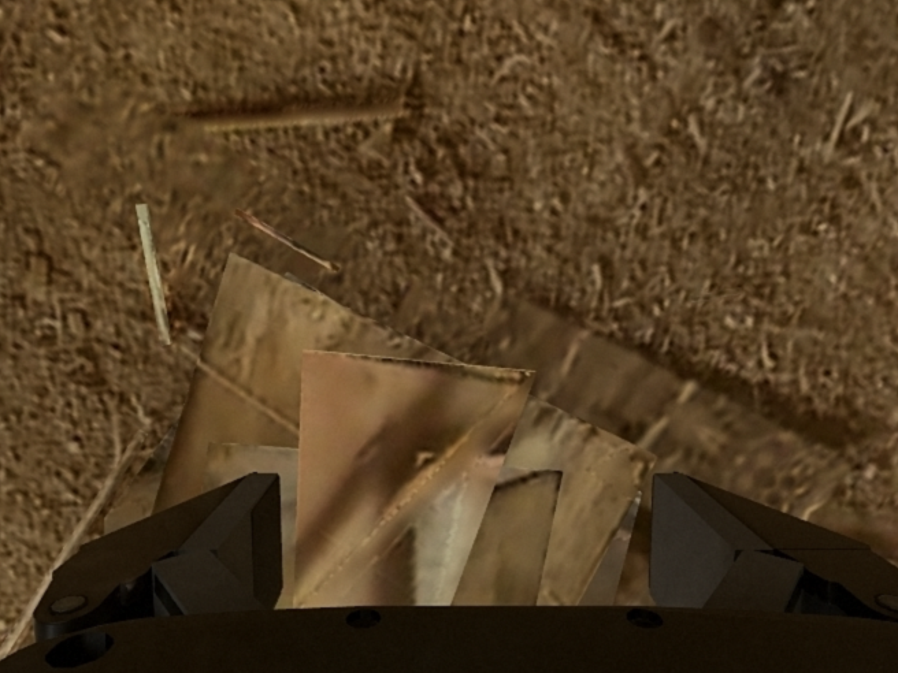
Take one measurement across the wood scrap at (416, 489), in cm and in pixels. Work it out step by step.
Actual span ≈ 5.7 cm
Edges: (298, 478), (489, 496)
Apparent span = √((489 − 298)² + (496 − 478)²) = 192 px
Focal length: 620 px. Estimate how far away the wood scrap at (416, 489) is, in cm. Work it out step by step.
Distance = focal length × actual span ÷ apparent span = 620 × 5.7 ÷ 192 = 18.4 cm
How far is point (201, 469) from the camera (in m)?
0.19
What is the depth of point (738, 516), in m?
0.11
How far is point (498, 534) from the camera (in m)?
0.19
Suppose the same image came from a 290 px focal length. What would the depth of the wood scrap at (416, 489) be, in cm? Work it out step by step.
Distance = focal length × actual span ÷ apparent span = 290 × 5.7 ÷ 192 = 8.6 cm
